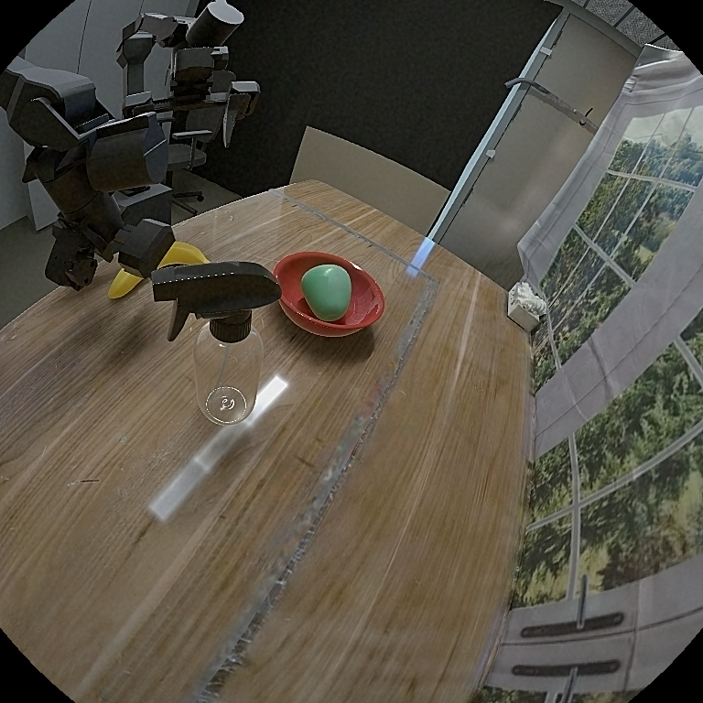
Operator: please estimate depth for the spray bottle at [235, 364]
[A] 221 mm
[B] 397 mm
Robot: A
Operator: please estimate depth for the crumpled tissue at [539, 308]
[A] 301 mm
[B] 933 mm
[C] 439 mm
[D] 640 mm
Robot: D
Operator: please estimate depth for the white box at [517, 316]
[A] 660 mm
[B] 1369 mm
Robot: A
Operator: please estimate depth for the spot at [414, 192]
[A] 6644 mm
[B] 12973 mm
[C] 1742 mm
[D] 3402 mm
Robot: C
Operator: please estimate depth for the green apple at [318, 290]
[A] 395 mm
[B] 601 mm
Robot: A
Operator: please estimate depth for the spot at [576, 457]
[A] 1078 mm
[B] 583 mm
[C] 316 mm
[D] 171 mm
Robot: C
